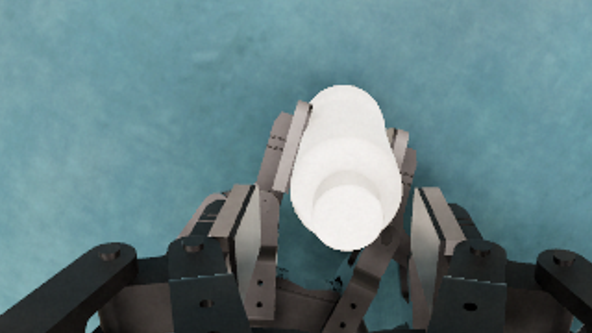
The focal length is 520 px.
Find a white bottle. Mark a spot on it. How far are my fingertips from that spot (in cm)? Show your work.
Where the fingertips would meet: pixel (336, 222), depth ~ 15.1 cm
White bottle: pixel (357, 141), depth ~ 16.3 cm
Forward = object depth - fingertip depth = 16.3 - 15.1 = 1.2 cm
Right of the fingertips ~ 0.7 cm
Down from the fingertips ~ -2.4 cm
Total distance = sqrt(forward**2 + right**2 + down**2) = sqrt(1.2**2 + 0.7**2 + (-2.4)**2) = 2.8 cm
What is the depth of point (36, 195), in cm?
27.8
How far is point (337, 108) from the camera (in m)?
0.205
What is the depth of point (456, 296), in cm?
8.5
